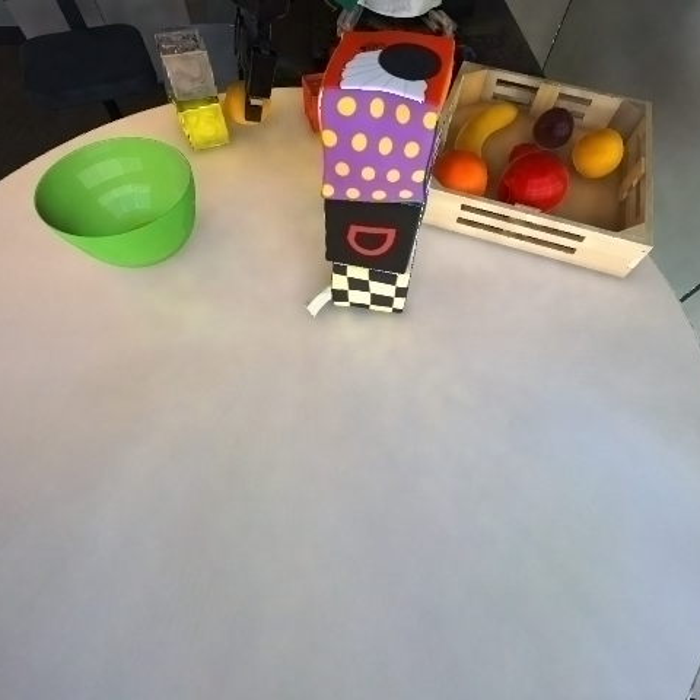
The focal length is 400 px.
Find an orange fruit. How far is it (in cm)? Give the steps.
Pixel: (461, 172)
Endpoints: (455, 189), (466, 148)
Size in pixels = sqrt((466 - 455)^2 + (189 - 148)^2) = 42 px
Actual size ≈ 5.0 cm
Distance from the camera = focal length * actual size / size in pixels = 400 * 5.0 / 42 = 47.6 cm
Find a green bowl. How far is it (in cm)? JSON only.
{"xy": [149, 197], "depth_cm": 49.1}
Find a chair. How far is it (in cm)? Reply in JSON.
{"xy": [76, 57], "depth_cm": 144.4}
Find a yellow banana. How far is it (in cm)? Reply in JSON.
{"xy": [483, 127], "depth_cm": 55.4}
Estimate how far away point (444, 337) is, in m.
0.436
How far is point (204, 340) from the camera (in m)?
0.423
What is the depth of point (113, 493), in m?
0.348
